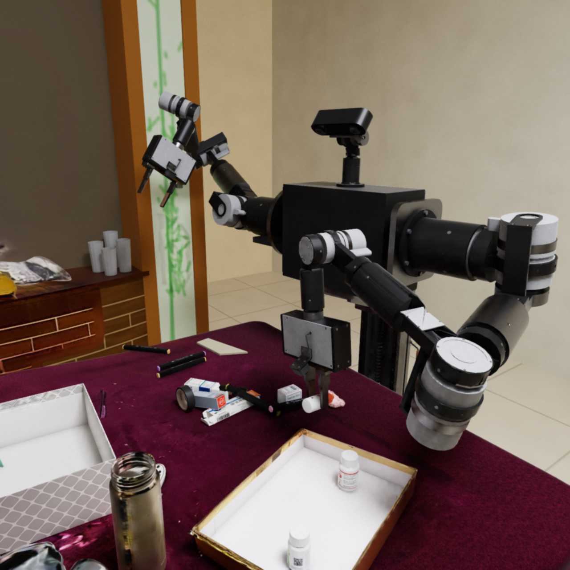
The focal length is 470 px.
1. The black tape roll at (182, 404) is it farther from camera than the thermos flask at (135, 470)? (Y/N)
Y
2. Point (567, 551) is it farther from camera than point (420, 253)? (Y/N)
N
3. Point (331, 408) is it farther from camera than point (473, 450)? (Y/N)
Y
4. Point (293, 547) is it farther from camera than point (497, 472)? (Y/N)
N
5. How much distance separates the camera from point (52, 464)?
about 888 millimetres
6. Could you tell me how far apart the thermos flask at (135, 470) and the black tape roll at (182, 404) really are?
about 438 millimetres
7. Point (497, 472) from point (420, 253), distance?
about 452 millimetres
